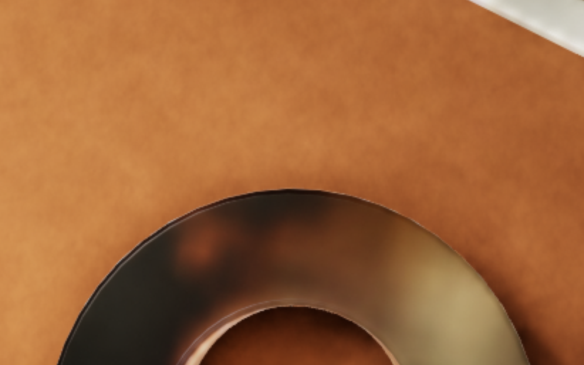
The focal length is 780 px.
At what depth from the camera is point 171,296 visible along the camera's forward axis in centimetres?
10.4

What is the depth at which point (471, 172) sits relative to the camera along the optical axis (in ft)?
0.41

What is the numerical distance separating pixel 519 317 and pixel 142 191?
0.207 feet

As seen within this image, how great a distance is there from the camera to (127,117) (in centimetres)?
12.7

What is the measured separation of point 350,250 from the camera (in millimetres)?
104

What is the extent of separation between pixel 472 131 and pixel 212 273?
4.9 cm

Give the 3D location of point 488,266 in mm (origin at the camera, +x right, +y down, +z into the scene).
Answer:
(31, 13, 122)

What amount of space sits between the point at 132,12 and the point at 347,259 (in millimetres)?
58

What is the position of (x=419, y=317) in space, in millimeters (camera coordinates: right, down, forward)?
(17, 18, 102)

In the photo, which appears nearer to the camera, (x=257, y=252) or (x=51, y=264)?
(x=257, y=252)

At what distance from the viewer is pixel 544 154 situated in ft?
0.41

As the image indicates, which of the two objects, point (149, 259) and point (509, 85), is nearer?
point (149, 259)

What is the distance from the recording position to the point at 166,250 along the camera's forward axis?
0.10 m

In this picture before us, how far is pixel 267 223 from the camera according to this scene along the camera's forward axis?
0.10m

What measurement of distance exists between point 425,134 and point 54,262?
0.06m

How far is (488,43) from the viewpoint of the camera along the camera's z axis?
12.7 centimetres

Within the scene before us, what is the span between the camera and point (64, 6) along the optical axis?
130mm

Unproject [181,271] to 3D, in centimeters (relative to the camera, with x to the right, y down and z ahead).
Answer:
(-1.5, 1.2, 10.4)

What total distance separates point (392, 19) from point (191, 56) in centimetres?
3.4

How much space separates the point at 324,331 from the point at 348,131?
3.2 cm
